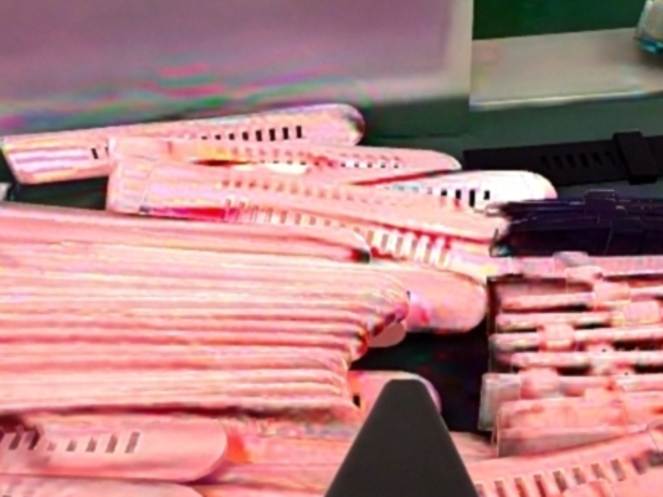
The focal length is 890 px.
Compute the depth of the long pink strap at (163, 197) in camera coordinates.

29.6cm

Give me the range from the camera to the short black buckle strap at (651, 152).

32.0cm

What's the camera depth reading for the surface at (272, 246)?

27.4cm

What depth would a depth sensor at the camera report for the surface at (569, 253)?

26.7cm

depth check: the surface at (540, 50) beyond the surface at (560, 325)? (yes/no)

Yes

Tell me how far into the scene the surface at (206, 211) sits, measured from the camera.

29.0cm

